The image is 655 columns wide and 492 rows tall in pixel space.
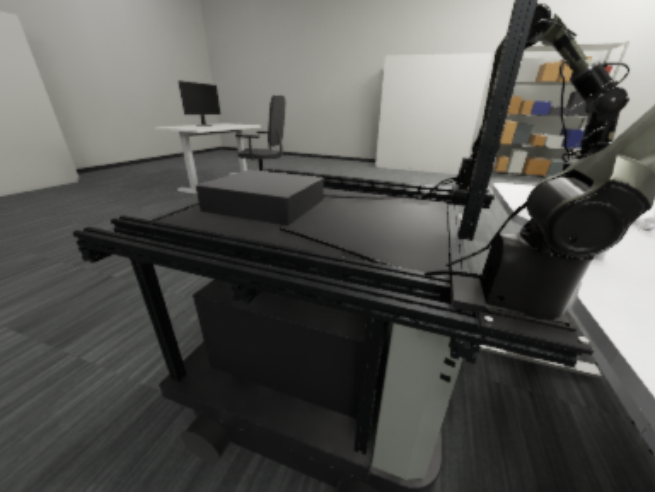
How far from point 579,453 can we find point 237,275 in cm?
123.9

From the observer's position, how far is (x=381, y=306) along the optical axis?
1.213 ft

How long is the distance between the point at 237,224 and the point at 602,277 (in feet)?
2.381

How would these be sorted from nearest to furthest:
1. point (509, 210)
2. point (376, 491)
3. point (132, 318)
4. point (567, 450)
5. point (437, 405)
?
point (437, 405), point (376, 491), point (509, 210), point (567, 450), point (132, 318)

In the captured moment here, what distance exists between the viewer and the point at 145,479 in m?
0.839

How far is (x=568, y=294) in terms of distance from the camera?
0.297m

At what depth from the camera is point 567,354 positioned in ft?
1.017

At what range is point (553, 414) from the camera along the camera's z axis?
1000 millimetres

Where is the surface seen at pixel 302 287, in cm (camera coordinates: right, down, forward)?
(-3.5, 6.1, 40.6)

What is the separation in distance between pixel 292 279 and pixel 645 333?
47.1 cm

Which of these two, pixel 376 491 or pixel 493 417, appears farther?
pixel 493 417

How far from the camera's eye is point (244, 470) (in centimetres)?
85.4

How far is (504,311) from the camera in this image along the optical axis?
0.325m

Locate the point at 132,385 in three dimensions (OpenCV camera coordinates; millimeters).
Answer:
(-762, 545, 1119)

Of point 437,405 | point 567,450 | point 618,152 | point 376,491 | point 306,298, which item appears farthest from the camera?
point 567,450

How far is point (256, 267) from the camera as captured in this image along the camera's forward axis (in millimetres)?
449

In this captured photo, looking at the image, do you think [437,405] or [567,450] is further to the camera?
[567,450]

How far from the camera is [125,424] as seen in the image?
38.68 inches

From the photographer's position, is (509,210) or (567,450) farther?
(567,450)

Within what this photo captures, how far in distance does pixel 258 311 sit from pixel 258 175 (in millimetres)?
398

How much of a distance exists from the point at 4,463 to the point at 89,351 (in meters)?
0.443

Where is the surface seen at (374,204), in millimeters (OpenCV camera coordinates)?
(143, -125, 828)

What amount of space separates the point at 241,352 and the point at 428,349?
541 mm
